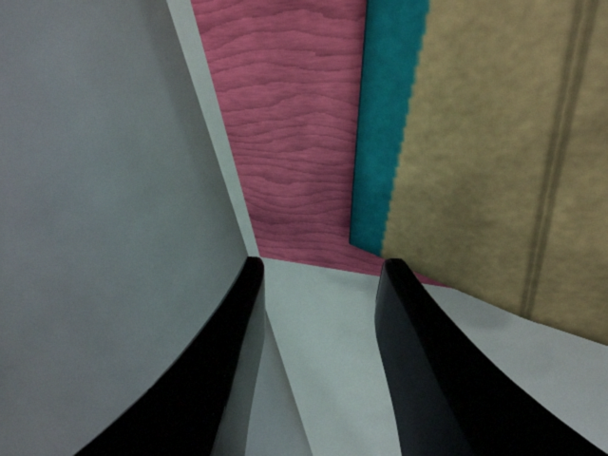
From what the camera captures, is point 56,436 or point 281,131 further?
point 56,436

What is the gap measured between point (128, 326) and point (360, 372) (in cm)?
20.1

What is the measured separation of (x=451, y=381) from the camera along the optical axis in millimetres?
65

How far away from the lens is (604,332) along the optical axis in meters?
0.127

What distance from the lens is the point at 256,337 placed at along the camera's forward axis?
0.304 ft

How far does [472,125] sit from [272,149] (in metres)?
0.075

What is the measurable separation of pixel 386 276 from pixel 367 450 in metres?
0.386

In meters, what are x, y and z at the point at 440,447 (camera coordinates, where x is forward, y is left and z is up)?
(0.065, -0.024, -0.039)

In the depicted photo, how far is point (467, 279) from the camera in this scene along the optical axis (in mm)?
139

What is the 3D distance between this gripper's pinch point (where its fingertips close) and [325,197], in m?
0.050

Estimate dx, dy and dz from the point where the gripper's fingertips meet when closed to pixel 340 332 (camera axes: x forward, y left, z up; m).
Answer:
(0.200, -0.026, -0.071)

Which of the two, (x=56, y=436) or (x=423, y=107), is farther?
(x=56, y=436)

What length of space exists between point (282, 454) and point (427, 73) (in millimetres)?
458

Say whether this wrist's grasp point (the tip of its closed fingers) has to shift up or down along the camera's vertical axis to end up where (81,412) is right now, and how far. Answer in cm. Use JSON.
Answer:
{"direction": "down", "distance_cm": 8.6}

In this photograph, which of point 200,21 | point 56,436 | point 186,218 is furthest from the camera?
point 186,218

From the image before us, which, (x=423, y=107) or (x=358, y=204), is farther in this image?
(x=358, y=204)

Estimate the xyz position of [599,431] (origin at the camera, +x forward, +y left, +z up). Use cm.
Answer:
(25.2, -20.2, -13.9)

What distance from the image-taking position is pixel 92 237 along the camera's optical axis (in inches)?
8.07

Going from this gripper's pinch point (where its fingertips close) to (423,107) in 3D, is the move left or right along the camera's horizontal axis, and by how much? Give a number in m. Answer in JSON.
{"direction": "right", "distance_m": 0.032}

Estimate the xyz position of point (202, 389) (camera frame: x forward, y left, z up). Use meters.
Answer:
(0.062, 0.017, -0.027)

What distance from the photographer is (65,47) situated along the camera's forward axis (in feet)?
0.605

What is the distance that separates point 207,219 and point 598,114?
0.246 meters

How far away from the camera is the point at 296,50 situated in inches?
4.86

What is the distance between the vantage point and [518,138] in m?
0.106

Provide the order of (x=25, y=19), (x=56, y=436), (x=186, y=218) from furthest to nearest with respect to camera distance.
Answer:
1. (x=186, y=218)
2. (x=56, y=436)
3. (x=25, y=19)

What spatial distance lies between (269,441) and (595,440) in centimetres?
29.5

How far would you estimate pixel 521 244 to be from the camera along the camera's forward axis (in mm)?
123
